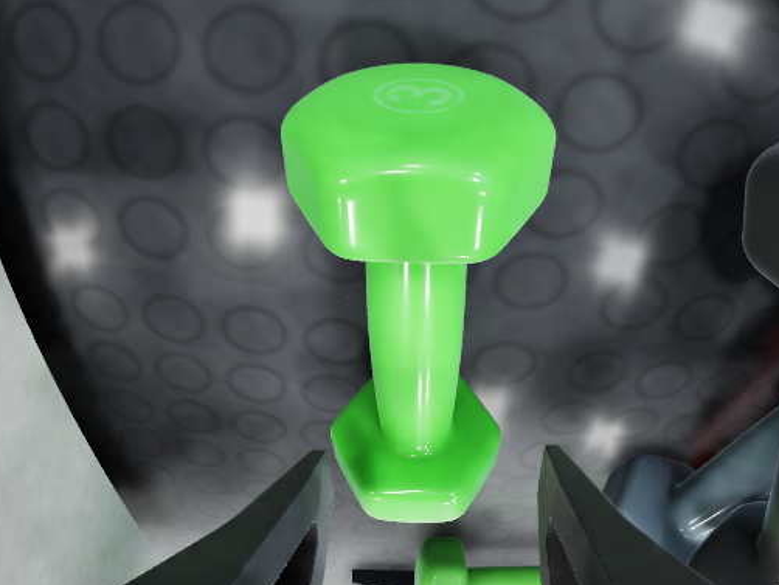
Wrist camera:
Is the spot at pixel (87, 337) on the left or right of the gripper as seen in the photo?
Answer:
The answer is left.
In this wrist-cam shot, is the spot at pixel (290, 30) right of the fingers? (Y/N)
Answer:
N.
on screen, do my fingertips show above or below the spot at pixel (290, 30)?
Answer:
In the picture, the fingertips are below the spot at pixel (290, 30).
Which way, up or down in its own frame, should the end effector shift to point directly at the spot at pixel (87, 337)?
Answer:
Move down.
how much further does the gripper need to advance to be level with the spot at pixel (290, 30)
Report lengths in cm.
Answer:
Around 8 cm forward.
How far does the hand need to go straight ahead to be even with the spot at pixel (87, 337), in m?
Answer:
About 0.10 m, forward only.
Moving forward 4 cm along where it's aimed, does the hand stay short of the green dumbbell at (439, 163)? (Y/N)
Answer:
N.
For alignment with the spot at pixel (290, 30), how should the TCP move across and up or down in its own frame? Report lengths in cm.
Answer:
Move 4 cm left and 8 cm up.
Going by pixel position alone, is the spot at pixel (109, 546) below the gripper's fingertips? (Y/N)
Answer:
Y.
